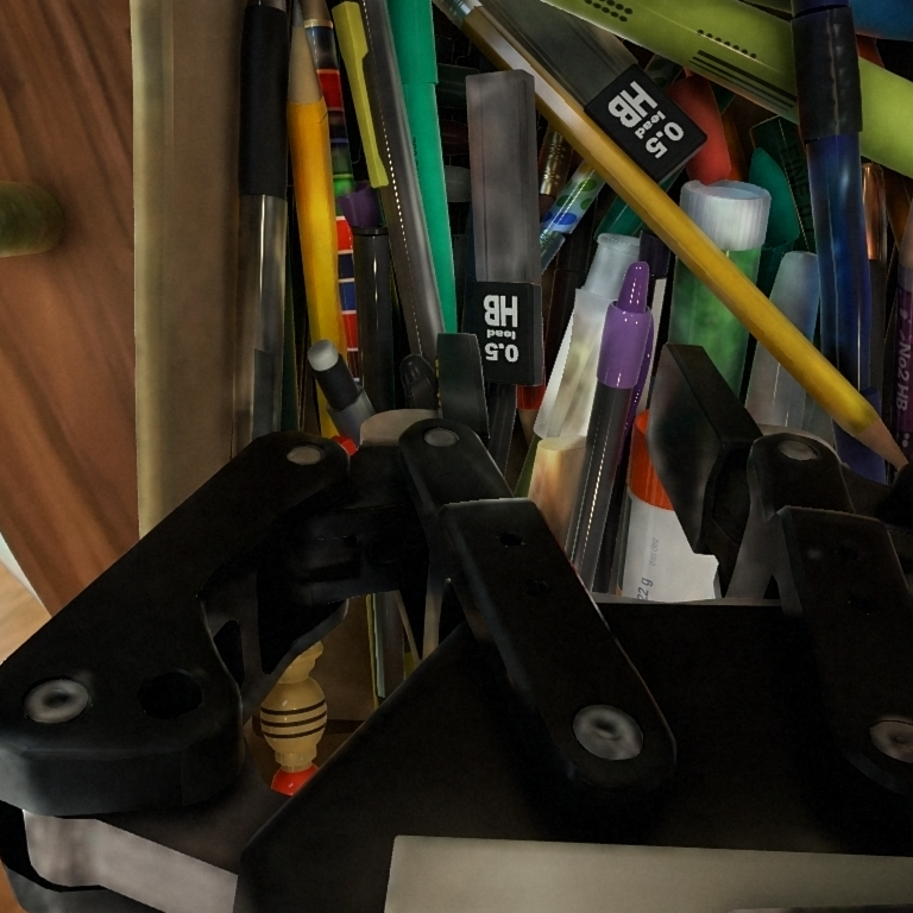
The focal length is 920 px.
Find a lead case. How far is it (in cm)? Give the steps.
Position in the image: (504, 142)
Edges: (499, 71), (507, 281)
Size in the image = √((507 − 499)² + (281 − 71)²) = 210 px
Real size ≈ 4.5 cm
Distance = focal length × real size ÷ size in the image = 920 × 4.5 ÷ 210 = 19.7 cm
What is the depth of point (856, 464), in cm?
20.6
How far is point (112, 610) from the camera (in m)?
0.091
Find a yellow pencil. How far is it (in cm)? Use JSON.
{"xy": [561, 118], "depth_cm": 20.8}
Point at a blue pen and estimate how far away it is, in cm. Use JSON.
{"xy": [822, 60], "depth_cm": 18.2}
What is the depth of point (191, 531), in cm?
10.3
